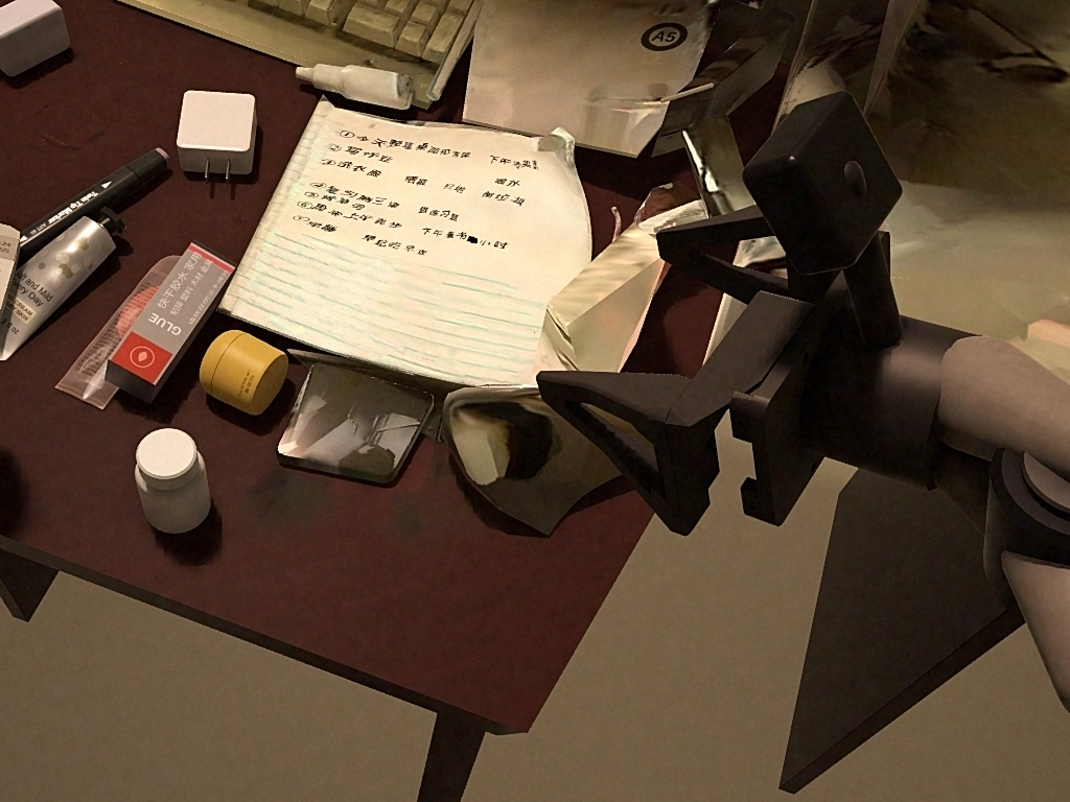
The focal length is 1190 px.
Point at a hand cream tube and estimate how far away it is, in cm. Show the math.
Pixel: (31, 286)
Edge pixels: (30, 259), (68, 297)
Apparent size = √((68 - 30)² + (297 - 259)²) = 54 px
True size ≈ 3.1 cm
Distance from the camera = focal length × true size / apparent size = 1190 × 3.1 / 54 = 68.3 cm
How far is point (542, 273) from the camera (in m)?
0.736
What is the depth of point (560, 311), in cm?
62.7
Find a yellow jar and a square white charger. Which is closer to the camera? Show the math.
Yellow jar: pixel (242, 367), depth ≈ 64.6 cm
Square white charger: pixel (204, 143), depth ≈ 73.7 cm
Depths: 64.6 < 73.7
Answer: yellow jar
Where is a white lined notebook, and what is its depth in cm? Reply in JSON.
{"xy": [445, 260], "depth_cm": 73.0}
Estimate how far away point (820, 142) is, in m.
0.359
